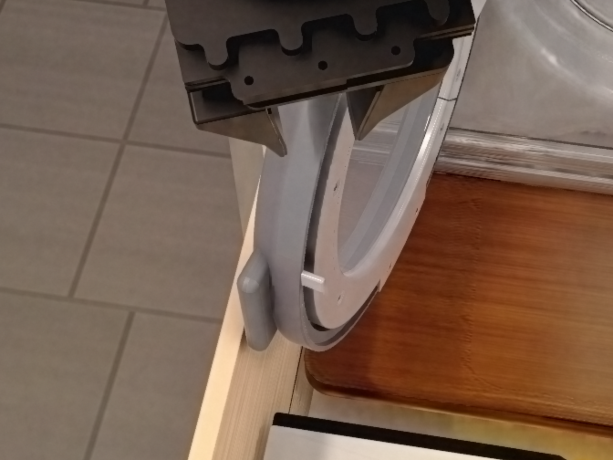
[request] How far away from the viewer does point <590, 146> sit, in metres?
[reply] 0.74 m
[request] How far is point <174, 350> from where the picture was taken, in metres?
[reply] 1.68 m
[request] In three-dimensional space, how far apart are point <144, 270> and point <331, 363>, in metres?
[reply] 1.09 m
[request] Could you estimate how far point <53, 37> is from the camera, in metres?
[reply] 2.02 m
[request] closest to cam between point <331, 363> and point <125, 381>?
[reply] point <331, 363>
[request] Point <496, 207> or point <144, 270>: which one is farther away from the camera?
[reply] point <144, 270>
